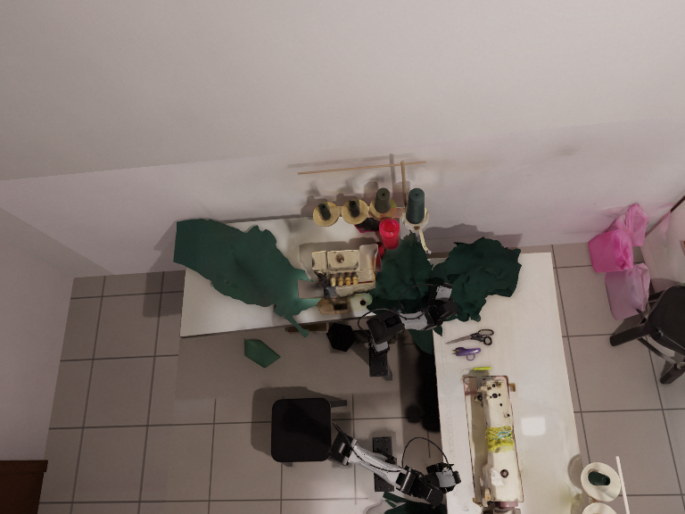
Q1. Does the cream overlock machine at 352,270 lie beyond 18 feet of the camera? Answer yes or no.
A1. no

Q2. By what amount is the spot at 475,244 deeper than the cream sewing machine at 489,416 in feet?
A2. 1.4

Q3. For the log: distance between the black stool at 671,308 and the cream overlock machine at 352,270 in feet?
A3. 5.2

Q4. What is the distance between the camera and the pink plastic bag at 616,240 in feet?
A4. 9.0

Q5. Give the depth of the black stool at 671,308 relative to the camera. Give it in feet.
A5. 8.5

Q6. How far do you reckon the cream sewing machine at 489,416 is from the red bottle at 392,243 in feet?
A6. 2.8

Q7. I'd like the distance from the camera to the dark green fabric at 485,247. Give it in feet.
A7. 7.9

